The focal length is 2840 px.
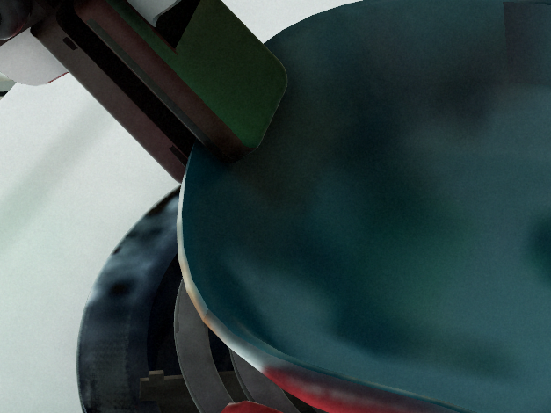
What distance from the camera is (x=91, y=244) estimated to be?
2.152 ft

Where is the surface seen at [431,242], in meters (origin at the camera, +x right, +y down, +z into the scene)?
(0.026, 0.006, 0.466)

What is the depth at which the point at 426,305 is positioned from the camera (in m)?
0.456

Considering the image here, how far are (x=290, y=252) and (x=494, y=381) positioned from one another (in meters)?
0.040

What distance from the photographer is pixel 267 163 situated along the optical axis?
467mm

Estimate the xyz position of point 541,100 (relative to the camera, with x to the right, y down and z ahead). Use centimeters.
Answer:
(4.6, -1.8, 48.8)

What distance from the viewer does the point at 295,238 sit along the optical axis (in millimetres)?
460

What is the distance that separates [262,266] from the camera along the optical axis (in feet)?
1.483

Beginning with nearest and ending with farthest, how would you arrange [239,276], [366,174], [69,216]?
[239,276] < [366,174] < [69,216]

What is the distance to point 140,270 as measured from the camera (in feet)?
2.115

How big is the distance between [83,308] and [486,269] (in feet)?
0.629

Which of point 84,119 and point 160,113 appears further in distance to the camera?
point 84,119

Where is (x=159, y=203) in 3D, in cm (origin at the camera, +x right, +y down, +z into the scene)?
(-2.7, -0.1, 66.7)

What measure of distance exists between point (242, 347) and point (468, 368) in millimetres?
41

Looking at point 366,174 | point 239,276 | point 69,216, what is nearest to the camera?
point 239,276

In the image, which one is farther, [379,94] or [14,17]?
[379,94]

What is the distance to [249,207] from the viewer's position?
45.8 centimetres

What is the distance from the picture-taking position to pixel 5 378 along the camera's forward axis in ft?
2.029

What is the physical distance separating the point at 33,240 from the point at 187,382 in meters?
0.071

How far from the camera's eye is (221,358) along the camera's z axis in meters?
0.641

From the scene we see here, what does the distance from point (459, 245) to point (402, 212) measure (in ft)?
0.039

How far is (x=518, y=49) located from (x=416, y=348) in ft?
0.223

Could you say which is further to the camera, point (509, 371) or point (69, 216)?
point (69, 216)
